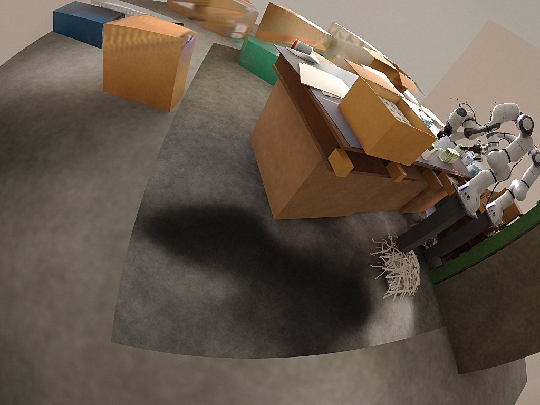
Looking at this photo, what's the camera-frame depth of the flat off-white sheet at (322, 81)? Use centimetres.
121 centimeters
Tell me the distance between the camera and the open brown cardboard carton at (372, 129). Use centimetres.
90 centimeters
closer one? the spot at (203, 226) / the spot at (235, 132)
the spot at (203, 226)
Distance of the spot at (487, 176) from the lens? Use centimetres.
106 centimeters
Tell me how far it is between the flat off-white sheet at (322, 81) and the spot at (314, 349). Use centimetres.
149 centimeters
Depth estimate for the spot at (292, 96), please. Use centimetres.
126 centimeters
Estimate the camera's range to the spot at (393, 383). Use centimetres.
116 centimeters
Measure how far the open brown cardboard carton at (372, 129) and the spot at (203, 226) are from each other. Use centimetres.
101 centimeters
